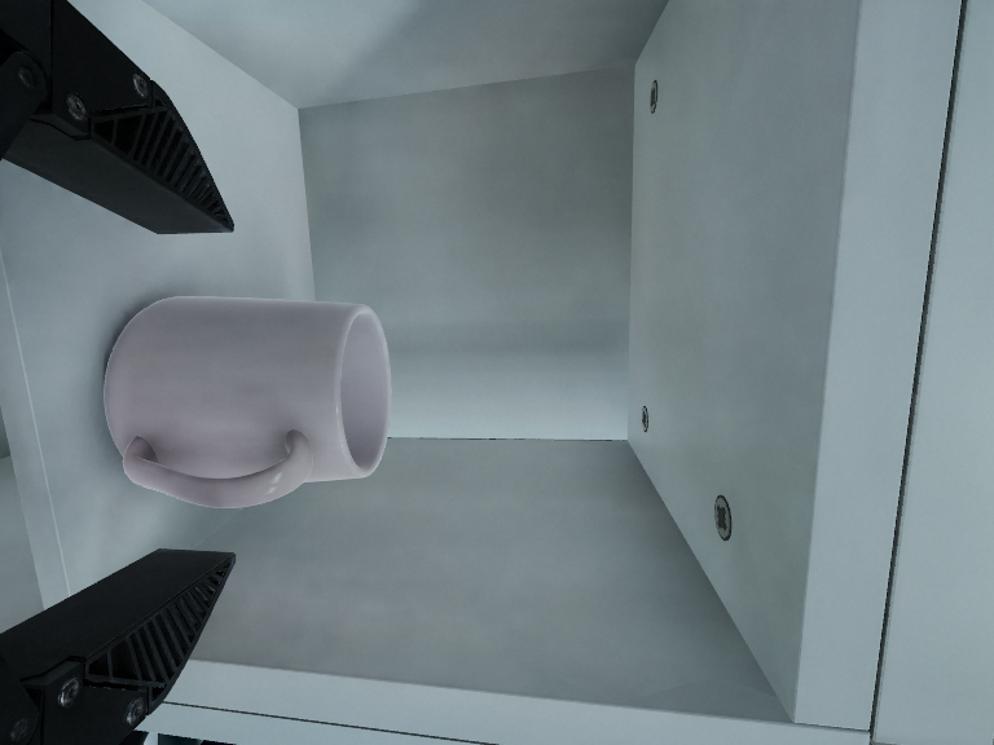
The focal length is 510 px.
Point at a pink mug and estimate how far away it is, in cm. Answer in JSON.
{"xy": [223, 392], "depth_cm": 18.4}
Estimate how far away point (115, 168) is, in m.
0.119
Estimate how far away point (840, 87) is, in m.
0.115
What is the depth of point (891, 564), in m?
0.130
